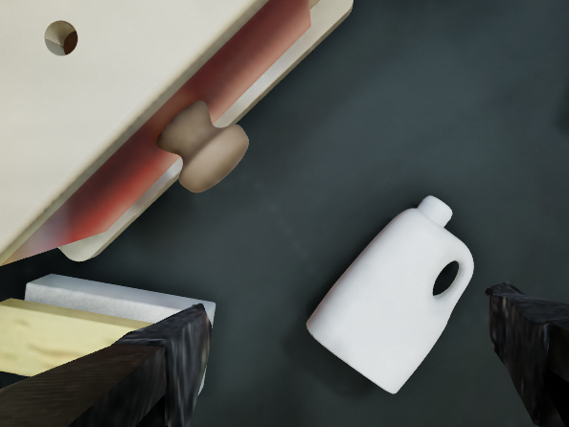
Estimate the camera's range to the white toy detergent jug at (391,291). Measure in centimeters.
21.4 cm.

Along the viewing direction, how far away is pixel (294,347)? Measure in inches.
9.7 in.

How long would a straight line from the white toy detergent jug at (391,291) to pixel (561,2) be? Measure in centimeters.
12.6 cm.

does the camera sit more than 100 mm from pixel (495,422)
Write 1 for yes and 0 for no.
1

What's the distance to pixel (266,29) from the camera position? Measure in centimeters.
17.5 cm.

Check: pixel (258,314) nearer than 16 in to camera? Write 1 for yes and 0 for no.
1

